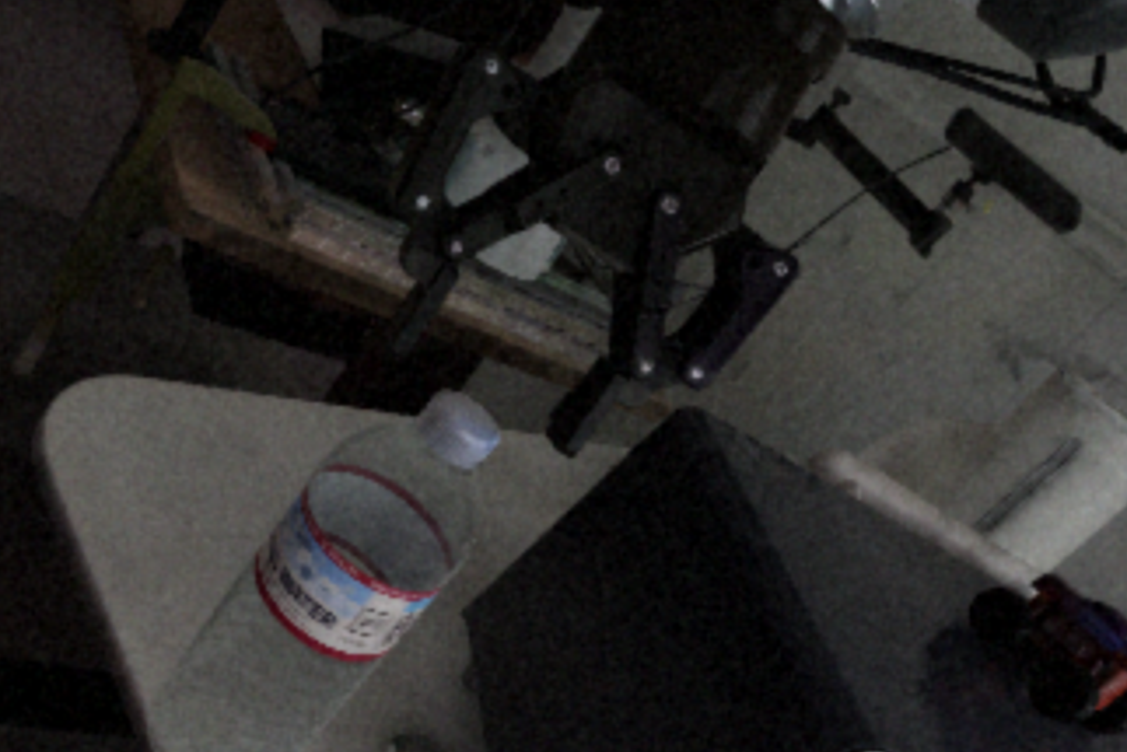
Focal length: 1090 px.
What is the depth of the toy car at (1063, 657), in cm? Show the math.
True size ≈ 5.0 cm
Edges: (1029, 686), (1120, 612)
Apparent size = sqrt((1120 - 1029)^2 + (686 - 612)^2) = 117 px
Depth = focal length * true size / apparent size = 1090 * 5.0 / 117 = 46.6 cm
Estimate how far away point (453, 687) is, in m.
0.59
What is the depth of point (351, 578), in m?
0.38
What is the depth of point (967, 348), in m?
1.84
